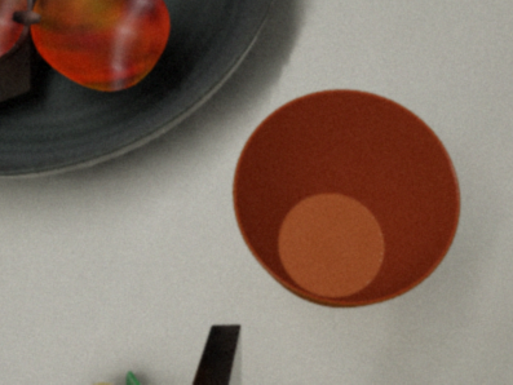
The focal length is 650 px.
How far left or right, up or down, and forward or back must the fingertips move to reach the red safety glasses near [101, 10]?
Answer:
Left by 12.0 cm; up by 9.0 cm; forward by 14.4 cm.
